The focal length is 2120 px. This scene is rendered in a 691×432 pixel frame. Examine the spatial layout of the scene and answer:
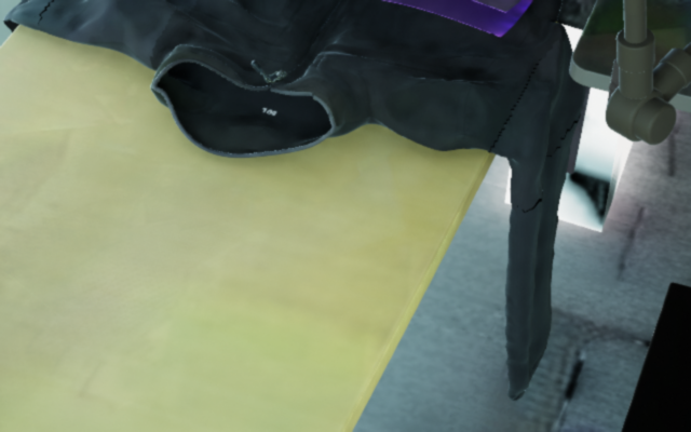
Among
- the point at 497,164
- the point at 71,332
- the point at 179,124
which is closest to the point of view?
the point at 71,332

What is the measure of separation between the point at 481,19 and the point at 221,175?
0.29 m

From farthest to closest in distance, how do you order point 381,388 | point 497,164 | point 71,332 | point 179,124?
point 497,164 → point 381,388 → point 179,124 → point 71,332

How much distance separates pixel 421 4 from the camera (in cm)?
192.1

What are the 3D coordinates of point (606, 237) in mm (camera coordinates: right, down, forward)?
(351, 28, 2854)

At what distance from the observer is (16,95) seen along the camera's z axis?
1870mm

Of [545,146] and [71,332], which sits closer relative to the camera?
[71,332]

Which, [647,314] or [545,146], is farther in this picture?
[647,314]

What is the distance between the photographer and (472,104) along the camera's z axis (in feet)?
6.13

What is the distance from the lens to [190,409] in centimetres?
159.4

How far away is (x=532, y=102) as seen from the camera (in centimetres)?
190.4

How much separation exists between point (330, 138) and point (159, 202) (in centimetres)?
17.4

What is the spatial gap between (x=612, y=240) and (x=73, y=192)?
122.5cm

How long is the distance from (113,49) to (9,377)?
40.9 centimetres

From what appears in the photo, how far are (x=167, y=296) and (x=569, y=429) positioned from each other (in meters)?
1.00

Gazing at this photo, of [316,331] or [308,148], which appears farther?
[308,148]

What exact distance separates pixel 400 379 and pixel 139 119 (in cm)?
85.3

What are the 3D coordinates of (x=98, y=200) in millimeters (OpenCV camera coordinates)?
(-206, -13, 1770)

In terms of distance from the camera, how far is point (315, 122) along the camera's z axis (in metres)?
1.86

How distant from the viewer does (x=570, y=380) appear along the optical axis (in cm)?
264.0

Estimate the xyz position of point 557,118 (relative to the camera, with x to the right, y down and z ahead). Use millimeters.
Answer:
(197, -91, 1968)

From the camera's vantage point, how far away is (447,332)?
269.2 cm

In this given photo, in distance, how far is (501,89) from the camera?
1.90 metres
